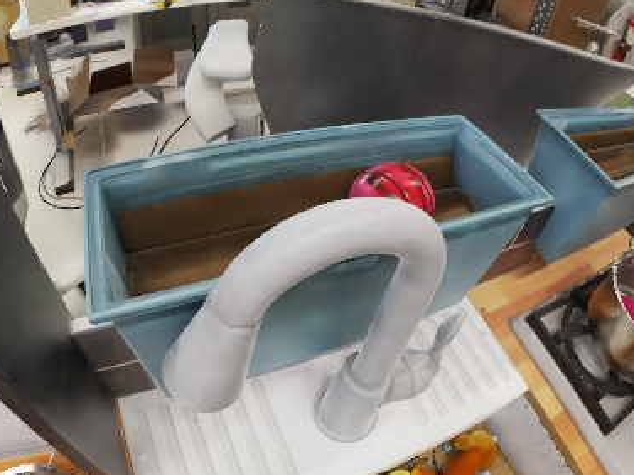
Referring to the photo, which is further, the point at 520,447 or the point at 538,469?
the point at 520,447

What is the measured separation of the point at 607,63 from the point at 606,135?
0.275ft

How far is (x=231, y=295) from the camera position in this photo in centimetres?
13.4

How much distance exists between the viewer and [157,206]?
0.229 m

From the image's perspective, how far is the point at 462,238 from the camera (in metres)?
0.230

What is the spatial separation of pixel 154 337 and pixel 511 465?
378 mm

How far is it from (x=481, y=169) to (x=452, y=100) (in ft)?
0.424

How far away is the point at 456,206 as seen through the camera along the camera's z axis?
0.287 metres

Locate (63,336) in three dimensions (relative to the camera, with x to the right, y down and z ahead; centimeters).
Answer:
(-13.6, 5.3, 19.7)

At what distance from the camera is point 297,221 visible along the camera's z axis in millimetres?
131

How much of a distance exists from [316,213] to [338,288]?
9.0 centimetres

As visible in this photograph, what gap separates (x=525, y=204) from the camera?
23.2 centimetres

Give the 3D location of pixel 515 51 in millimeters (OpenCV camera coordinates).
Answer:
(173, -160, 318)

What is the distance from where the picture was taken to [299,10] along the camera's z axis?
0.335 metres

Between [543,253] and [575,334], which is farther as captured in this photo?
[543,253]

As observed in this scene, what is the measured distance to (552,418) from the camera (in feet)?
1.022

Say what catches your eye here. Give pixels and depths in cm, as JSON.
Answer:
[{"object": "large silver pot", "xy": [626, 352], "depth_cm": 28.6}, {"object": "grey faucet spout", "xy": [204, 379], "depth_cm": 15.4}, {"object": "grey faucet lever", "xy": [419, 368], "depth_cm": 26.8}]

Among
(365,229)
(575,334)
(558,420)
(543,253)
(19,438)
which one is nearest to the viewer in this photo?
(365,229)
